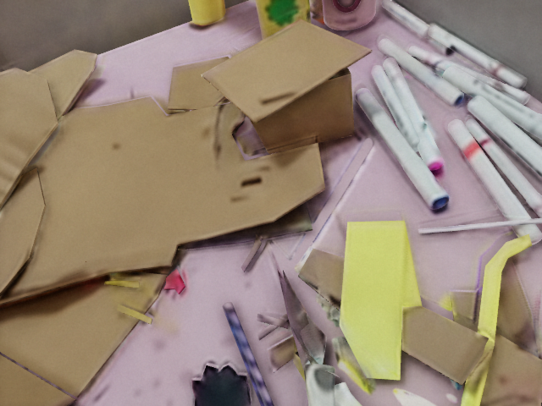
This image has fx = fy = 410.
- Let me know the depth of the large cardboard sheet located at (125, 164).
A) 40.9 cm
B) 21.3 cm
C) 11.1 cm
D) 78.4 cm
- A
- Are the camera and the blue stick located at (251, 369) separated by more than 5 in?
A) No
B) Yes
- B
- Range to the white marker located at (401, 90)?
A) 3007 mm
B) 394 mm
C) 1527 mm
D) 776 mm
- B
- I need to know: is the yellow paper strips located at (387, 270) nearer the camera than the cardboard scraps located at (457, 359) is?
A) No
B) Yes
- A
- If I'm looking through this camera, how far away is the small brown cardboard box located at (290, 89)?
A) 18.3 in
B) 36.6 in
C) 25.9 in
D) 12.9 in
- D
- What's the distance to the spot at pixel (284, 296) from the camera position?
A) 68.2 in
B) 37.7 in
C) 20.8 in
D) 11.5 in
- D
